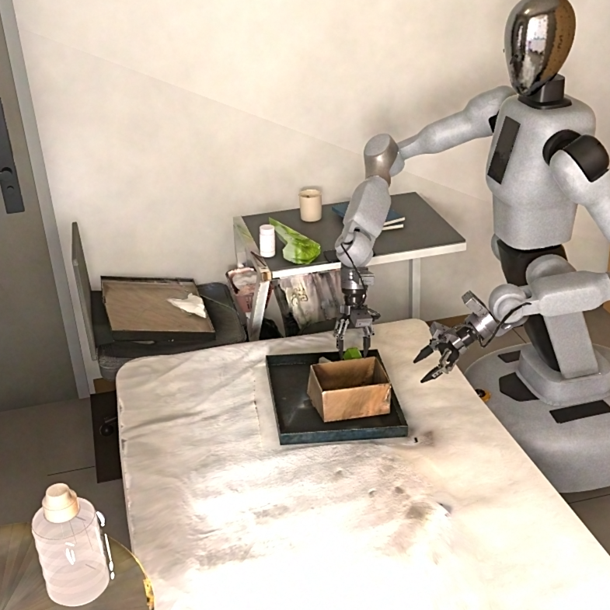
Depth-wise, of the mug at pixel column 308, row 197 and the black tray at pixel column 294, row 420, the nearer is the black tray.
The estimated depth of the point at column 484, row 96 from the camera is 2.51 m.
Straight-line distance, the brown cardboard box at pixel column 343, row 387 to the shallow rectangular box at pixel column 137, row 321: 0.75 m.
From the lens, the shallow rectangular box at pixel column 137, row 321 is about 2.88 m away.
